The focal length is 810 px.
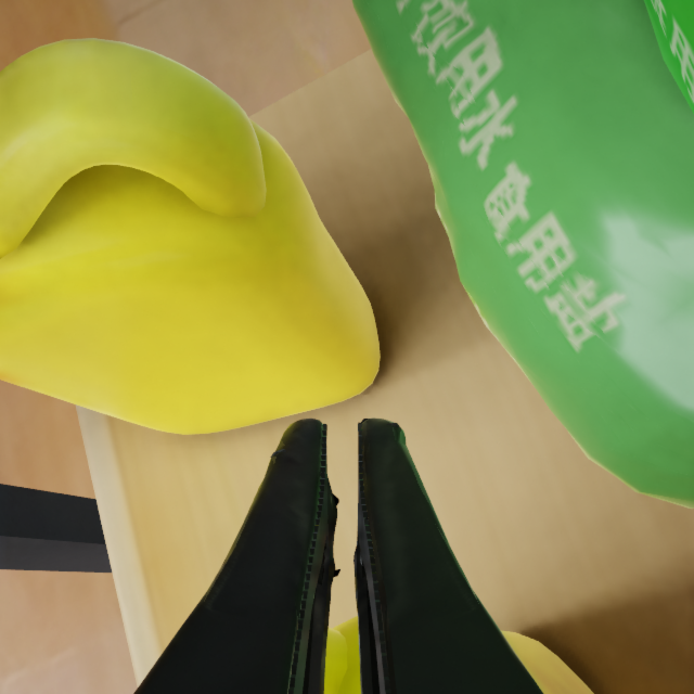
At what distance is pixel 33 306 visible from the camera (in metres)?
0.236

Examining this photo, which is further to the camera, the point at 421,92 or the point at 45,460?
the point at 45,460

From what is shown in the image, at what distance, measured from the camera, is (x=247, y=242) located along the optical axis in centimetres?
23.6

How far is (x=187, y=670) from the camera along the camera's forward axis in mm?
63

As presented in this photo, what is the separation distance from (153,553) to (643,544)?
0.231m

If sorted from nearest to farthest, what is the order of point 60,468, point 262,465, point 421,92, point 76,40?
point 76,40
point 421,92
point 262,465
point 60,468

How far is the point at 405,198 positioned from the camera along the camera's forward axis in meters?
0.410

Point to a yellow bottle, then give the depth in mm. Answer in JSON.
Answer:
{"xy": [153, 213], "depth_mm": 223}

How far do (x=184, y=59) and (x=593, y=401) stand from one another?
140.5 centimetres

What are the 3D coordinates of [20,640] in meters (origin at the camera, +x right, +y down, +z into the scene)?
(-0.498, 0.446, 1.234)

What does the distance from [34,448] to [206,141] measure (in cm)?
123.2

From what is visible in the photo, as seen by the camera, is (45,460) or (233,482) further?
(45,460)

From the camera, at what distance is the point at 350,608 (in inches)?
14.31

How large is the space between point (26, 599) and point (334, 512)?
1297 millimetres

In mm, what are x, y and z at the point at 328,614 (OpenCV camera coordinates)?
(-2, 33, 100)

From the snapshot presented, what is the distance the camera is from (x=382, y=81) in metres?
0.434

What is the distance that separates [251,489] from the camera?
0.396 m

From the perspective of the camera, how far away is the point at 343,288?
323 mm
